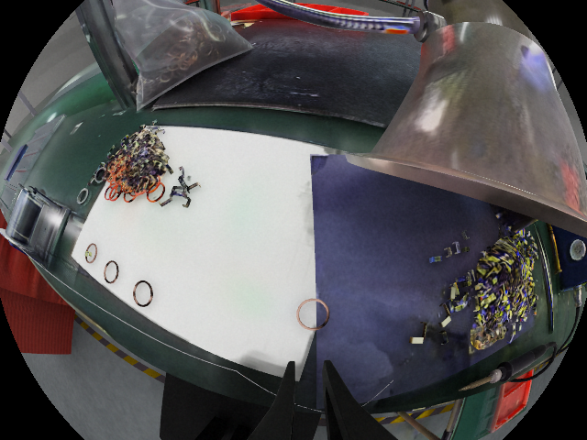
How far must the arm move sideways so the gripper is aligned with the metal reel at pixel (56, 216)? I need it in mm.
About 354 mm to the left.
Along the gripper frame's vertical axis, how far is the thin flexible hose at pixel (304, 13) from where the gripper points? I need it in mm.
The TCP, moving up or down in gripper coordinates to center on the thin flexible hose at pixel (304, 13), needs to go 216 mm up.
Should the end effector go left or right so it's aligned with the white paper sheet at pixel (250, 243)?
It's left for the white paper sheet at pixel (250, 243).
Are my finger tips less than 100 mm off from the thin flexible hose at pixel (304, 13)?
no
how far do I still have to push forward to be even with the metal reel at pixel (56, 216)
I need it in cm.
About 9.0 cm, forward only.
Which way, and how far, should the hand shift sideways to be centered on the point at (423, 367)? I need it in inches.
About 3.8 in to the right, I think.
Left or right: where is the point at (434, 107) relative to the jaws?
For the point at (434, 107), it's right.
